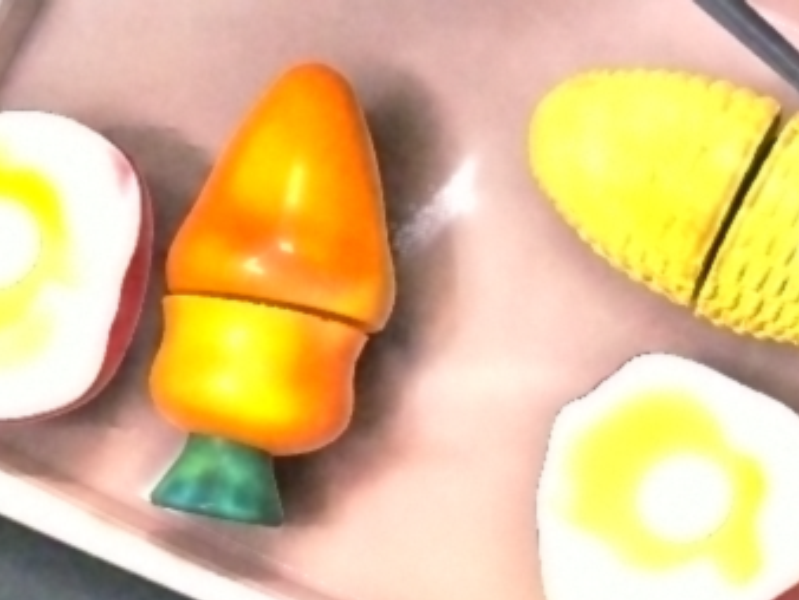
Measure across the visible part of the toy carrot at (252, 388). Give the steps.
Actual size ≈ 3.6 cm
Endpoints: (227, 519), (268, 307)
Apparent size = √((268 − 227)² + (519 − 307)²) = 216 px
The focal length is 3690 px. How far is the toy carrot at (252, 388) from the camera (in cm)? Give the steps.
Distance = focal length × actual size / apparent size = 3690 × 3.6 / 216 = 61.5 cm
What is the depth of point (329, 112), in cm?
61.8
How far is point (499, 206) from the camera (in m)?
0.648
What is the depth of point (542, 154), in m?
0.622
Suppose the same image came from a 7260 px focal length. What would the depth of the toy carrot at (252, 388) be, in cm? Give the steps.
Distance = focal length × actual size / apparent size = 7260 × 3.6 / 216 = 121.0 cm
